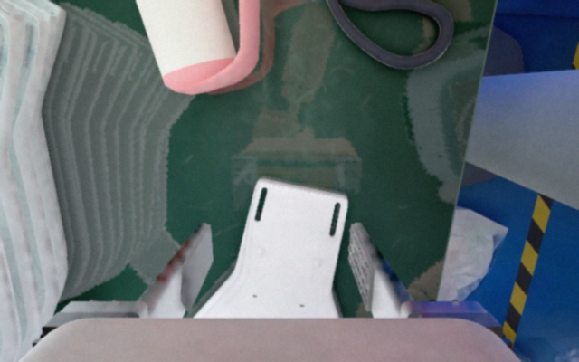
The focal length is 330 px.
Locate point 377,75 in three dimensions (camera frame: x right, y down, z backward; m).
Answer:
(0.057, -0.069, -0.214)

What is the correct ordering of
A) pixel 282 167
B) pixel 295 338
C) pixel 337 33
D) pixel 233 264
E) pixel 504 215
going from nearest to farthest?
1. pixel 295 338
2. pixel 337 33
3. pixel 282 167
4. pixel 233 264
5. pixel 504 215

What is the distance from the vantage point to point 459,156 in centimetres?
22.5

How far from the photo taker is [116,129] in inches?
9.11

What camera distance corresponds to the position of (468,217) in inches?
36.99

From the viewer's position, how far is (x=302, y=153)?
230mm

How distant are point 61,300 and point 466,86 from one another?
34.7 centimetres

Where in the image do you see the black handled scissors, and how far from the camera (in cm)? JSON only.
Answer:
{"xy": [349, 31], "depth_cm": 20.2}

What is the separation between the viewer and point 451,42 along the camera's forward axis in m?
0.21

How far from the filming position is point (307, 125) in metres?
0.23

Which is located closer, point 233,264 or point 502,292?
point 233,264

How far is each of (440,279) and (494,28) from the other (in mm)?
848

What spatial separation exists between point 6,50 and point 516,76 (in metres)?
0.64

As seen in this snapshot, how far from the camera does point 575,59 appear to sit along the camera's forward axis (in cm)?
88.3

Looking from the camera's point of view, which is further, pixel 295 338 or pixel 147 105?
pixel 147 105

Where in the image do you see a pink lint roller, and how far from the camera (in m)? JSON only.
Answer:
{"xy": [192, 44], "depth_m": 0.171}

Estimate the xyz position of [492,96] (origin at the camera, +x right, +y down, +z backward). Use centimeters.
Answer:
(32.6, -13.6, -52.7)

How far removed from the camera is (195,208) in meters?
0.24

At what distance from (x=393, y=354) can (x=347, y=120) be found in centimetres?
16.3
